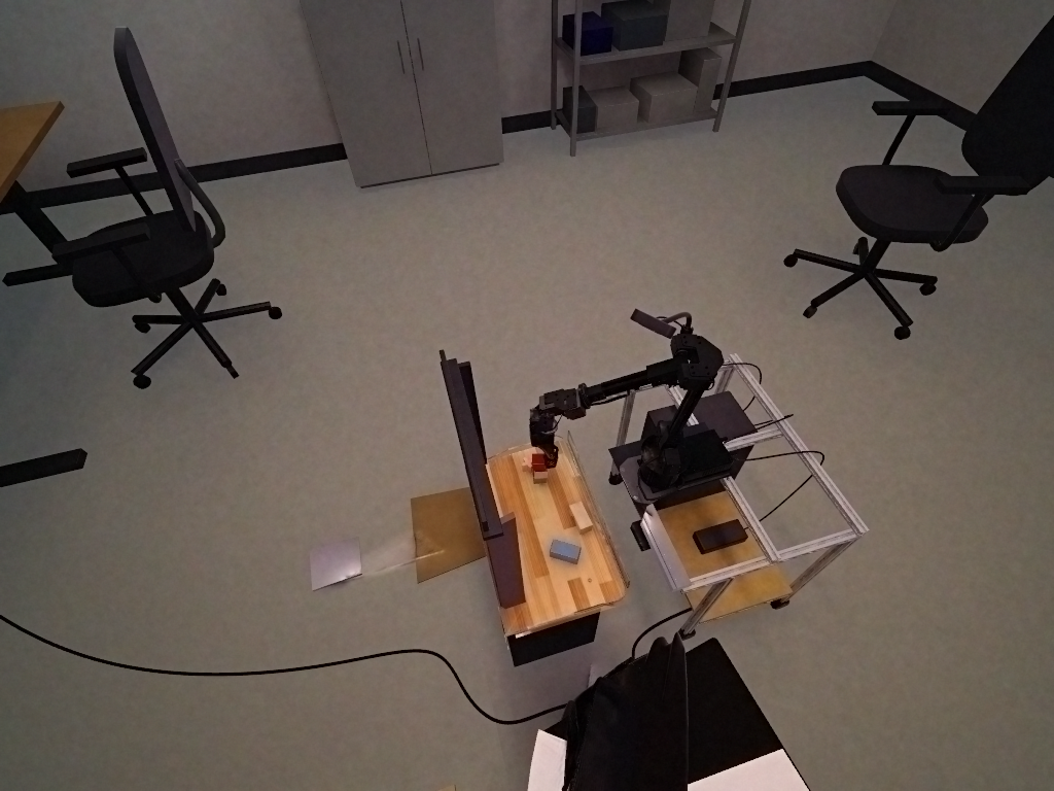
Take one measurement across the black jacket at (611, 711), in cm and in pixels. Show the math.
Actual size ≈ 22.6 cm
Endpoints: (563, 711), (687, 711)
Apparent size = 687 - 563 = 124 px
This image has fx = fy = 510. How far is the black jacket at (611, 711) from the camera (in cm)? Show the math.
Distance from the camera = focal length × actual size / apparent size = 510 × 22.6 / 124 = 93.0 cm
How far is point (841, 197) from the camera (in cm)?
208.4
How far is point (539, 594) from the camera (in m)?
1.036
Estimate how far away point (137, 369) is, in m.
2.076
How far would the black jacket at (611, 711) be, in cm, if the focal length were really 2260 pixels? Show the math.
Distance from the camera = focal length × actual size / apparent size = 2260 × 22.6 / 124 = 411.9 cm
